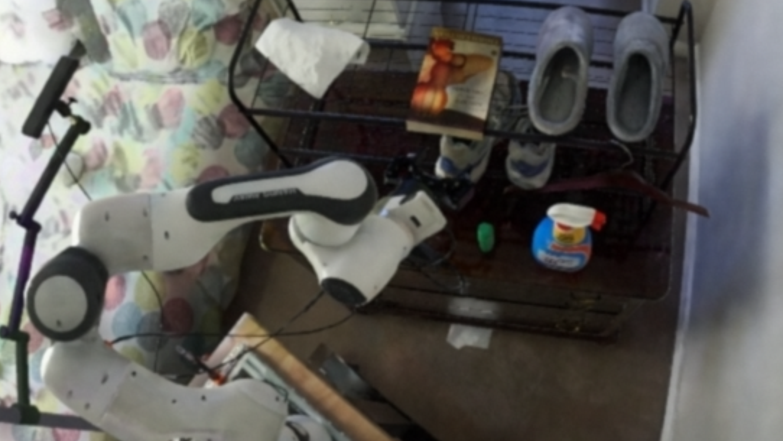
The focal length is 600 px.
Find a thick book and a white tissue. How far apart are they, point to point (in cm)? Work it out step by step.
Thick book: at (439, 87), depth ≈ 101.0 cm
White tissue: at (325, 58), depth ≈ 108.2 cm
Offset across the image ≈ 22.3 cm
Depth offset = 108.2 - 101.0 = 7.2 cm
Straight-line distance = sqrt(offset across the image^2 + depth offset^2) = sqrt(22.3^2 + 7.2^2) = 23.4 cm
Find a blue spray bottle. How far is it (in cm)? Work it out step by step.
Location: (552, 245)
Edge pixels: (533, 238), (590, 252)
Apparent size = sqrt((590 - 533)^2 + (252 - 238)^2) = 59 px
Actual size ≈ 11.5 cm
Depth = focal length * actual size / apparent size = 600 * 11.5 / 59 = 116.9 cm
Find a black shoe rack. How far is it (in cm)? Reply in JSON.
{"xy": [233, 97], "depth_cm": 104.1}
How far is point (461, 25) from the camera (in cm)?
238.5
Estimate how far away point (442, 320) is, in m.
1.913
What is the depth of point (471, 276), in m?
1.252
